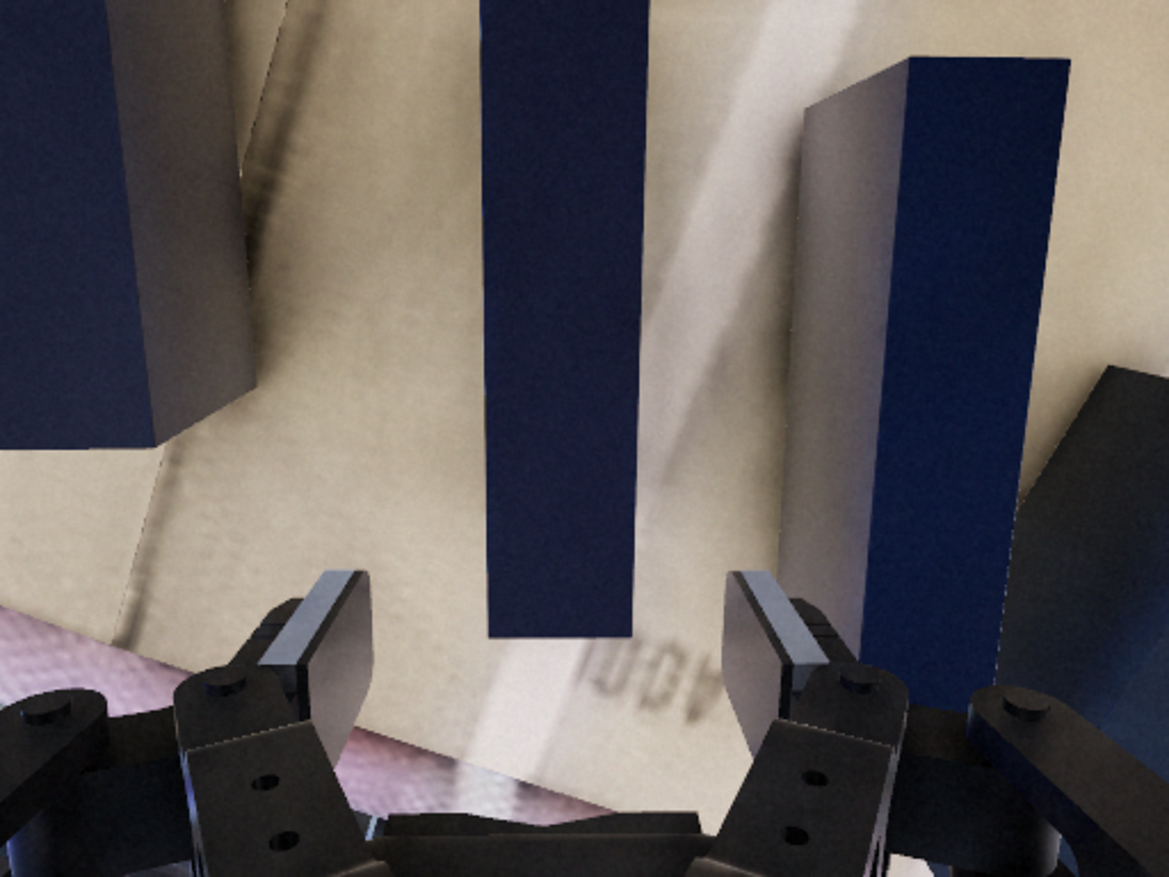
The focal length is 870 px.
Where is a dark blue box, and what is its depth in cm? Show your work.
Position in the image: (551, 585)
Edges: (484, 319), (641, 319)
Size in pixels = 641 − 484 = 157 px
Physical size ≈ 3.4 cm
Distance = focal length × physical size ÷ size in pixels = 870 × 3.4 ÷ 157 = 18.8 cm
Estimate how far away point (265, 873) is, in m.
0.07
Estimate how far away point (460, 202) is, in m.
0.26
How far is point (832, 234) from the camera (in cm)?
22.9
